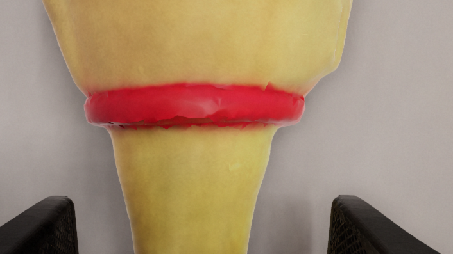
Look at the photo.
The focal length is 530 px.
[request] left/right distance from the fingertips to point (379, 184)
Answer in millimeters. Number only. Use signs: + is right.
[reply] +47
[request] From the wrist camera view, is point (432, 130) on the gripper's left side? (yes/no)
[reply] No.
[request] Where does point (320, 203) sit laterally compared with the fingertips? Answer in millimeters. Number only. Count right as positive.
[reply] +32
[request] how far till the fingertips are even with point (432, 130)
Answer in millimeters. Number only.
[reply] 22
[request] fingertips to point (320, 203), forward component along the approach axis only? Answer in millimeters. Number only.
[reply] 24
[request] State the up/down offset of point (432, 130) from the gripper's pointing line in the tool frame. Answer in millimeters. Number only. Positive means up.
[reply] +17
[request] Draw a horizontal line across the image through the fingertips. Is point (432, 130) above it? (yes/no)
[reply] Yes.
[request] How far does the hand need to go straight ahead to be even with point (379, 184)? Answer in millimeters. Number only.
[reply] 21
